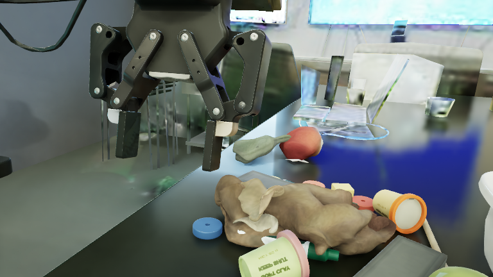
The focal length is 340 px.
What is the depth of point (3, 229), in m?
1.700
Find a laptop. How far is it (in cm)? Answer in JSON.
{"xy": [399, 62], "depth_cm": 105.3}
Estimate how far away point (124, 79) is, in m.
0.259
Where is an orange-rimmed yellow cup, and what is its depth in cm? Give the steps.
Pixel: (405, 217)
Opposite edges: (401, 228), (415, 199)
Apparent span = sqrt((415 - 401)^2 + (228 - 199)^2) = 32 px
Physical span: about 4.2 cm
Distance = focal length * physical span / apparent span = 340 * 4.2 / 32 = 44.6 cm
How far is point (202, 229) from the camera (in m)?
0.406
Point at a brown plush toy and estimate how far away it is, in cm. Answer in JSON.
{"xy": [329, 222], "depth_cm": 36.5}
